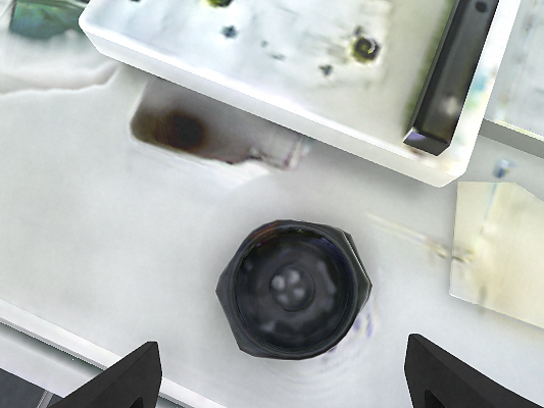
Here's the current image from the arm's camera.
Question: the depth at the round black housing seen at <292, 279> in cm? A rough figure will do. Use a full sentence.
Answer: Relative to the camera, the round black housing seen at <292, 279> sits at a depth of 14 centimeters.

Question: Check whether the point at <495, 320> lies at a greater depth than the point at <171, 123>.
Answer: no

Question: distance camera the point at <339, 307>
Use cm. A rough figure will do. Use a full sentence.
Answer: The point at <339, 307> has a depth from the camera of 14 centimeters.

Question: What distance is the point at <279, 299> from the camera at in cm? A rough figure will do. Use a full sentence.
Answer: From the lens, the point at <279, 299> is about 14 centimeters away.

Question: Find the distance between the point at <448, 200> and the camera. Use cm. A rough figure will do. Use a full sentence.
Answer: The depth at the point at <448, 200> is 16 centimeters.

